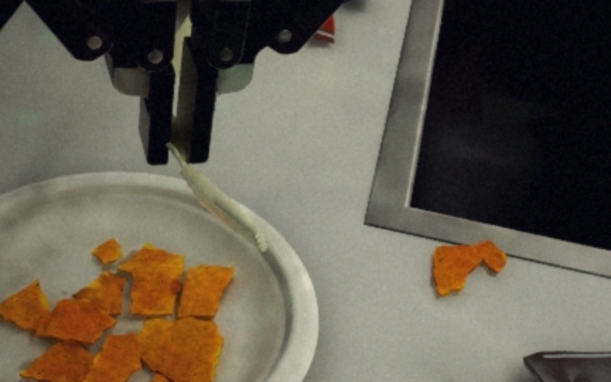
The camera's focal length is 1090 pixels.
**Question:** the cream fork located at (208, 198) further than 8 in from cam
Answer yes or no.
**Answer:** yes

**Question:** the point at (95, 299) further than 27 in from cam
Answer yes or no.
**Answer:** no

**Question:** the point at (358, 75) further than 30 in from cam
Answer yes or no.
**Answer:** no

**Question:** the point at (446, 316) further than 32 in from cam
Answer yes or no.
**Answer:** no

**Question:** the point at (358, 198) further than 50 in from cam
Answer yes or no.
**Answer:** no

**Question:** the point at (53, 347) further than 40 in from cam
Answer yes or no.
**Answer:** no

